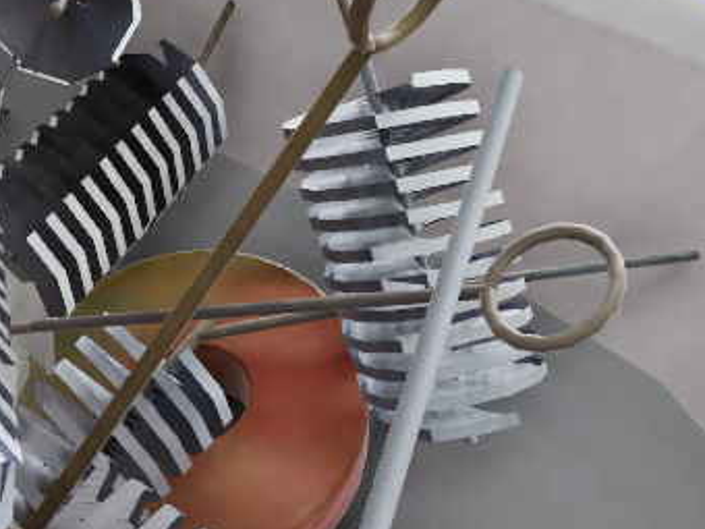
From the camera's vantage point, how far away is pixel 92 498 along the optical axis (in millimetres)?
87

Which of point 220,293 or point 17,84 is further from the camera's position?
point 17,84

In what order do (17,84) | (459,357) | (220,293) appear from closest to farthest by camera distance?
(459,357), (220,293), (17,84)

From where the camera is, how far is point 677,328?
0.143 metres

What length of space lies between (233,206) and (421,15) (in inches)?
3.70

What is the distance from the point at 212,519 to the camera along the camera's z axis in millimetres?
118

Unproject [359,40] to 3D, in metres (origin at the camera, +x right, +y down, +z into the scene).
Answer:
(0.000, -0.015, 0.065)

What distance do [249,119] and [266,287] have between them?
38mm

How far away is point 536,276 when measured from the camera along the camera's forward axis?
127mm

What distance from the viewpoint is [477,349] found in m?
0.123

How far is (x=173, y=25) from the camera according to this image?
0.531 ft

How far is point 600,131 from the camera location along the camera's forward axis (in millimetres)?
140

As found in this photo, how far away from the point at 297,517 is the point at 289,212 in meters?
0.058

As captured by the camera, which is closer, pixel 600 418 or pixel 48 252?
pixel 48 252

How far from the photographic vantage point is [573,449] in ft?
0.458

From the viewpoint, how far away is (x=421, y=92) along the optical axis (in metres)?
0.113

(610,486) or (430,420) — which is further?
(610,486)

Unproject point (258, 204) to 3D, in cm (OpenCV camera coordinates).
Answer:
(-0.7, -0.4, 7.1)

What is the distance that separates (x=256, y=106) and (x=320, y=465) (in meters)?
0.065

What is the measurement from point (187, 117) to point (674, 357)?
3.07 inches

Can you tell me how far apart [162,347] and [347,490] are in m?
0.057

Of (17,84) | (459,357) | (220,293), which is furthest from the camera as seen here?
(17,84)

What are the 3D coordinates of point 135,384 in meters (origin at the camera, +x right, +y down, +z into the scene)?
(-0.016, 0.009, 0.075)
